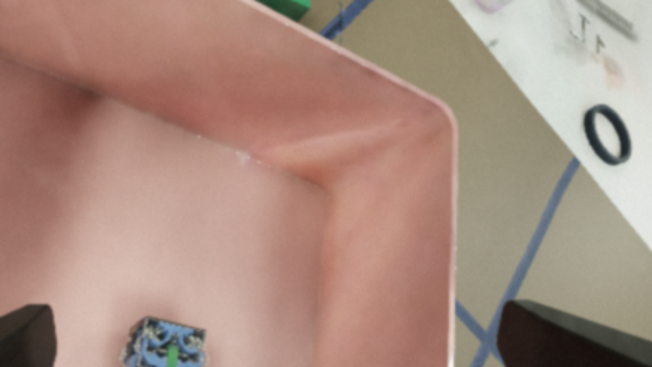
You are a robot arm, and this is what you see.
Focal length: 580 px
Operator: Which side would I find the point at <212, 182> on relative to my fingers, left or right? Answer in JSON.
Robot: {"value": "left"}
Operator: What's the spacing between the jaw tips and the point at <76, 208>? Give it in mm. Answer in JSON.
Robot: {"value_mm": 210}
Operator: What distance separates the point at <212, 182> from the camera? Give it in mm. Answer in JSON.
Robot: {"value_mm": 340}
